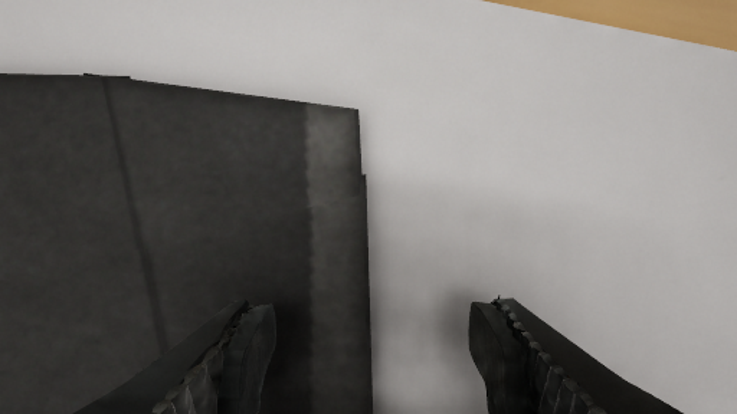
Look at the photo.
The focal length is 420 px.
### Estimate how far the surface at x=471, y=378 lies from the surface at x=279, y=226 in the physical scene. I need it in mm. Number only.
67

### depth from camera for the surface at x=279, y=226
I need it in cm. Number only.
11.2

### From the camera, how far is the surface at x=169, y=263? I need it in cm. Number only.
11.2

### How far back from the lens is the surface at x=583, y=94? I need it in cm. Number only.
11.7

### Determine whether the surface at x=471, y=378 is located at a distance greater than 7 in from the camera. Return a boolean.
False

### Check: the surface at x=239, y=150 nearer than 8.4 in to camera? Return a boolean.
True

